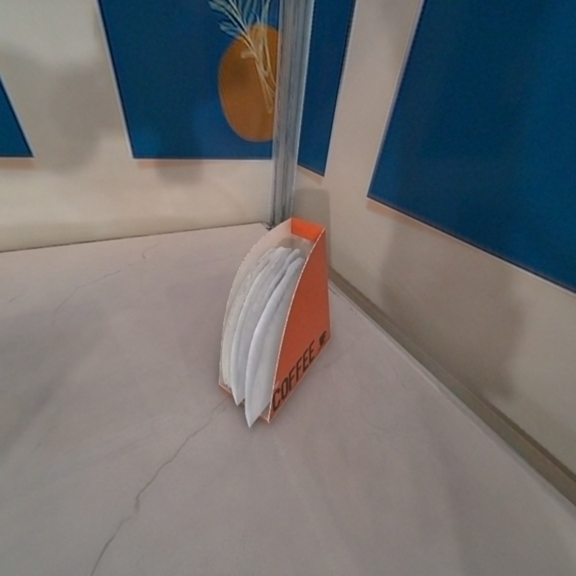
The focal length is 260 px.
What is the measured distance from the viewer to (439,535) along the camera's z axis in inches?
6.79

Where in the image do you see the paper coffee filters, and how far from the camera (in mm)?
[238,366], 211 mm

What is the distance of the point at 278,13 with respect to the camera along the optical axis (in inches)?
15.95

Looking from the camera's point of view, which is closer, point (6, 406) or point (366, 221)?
point (6, 406)

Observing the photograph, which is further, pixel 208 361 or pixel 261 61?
pixel 261 61

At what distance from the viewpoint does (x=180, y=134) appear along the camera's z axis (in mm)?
433

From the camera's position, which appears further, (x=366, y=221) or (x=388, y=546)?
(x=366, y=221)

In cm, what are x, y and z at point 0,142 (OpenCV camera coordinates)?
(-38.8, -19.7, 34.5)

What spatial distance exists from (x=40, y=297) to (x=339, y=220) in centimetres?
43.6

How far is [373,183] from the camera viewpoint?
35.6 cm

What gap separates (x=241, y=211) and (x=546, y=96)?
47.1cm

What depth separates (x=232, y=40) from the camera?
39.7 centimetres

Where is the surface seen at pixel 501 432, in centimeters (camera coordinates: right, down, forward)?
(23.0, 15.5, 27.5)

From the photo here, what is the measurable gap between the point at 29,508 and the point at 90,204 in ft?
1.375

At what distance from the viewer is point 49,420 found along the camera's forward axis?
20.9 cm

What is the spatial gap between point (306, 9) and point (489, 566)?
66.2cm

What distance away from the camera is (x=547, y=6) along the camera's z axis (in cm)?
18.4

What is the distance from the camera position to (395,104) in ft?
0.994
